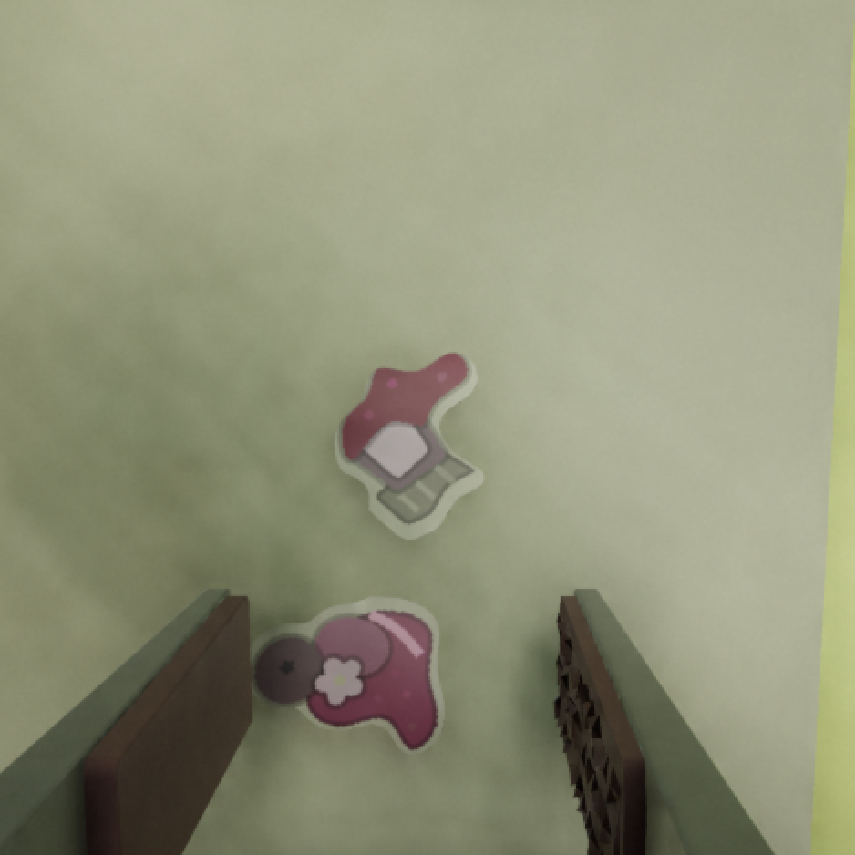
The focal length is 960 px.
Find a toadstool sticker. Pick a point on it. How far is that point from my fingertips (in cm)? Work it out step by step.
Where the fingertips would meet: pixel (402, 658), depth ≈ 14.0 cm
Toadstool sticker: pixel (398, 414), depth ≈ 17.3 cm
Ahead = object depth - fingertip depth = 17.3 - 14.0 = 3.3 cm
Right of the fingertips ≈ -0.3 cm
Down from the fingertips ≈ -3.6 cm
Total distance = √(ahead² + right² + down²) = √(3.3² + (-0.3)² + (-3.6)²) = 4.9 cm
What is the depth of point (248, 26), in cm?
19.3
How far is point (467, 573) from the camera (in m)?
0.168
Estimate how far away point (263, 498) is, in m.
0.171
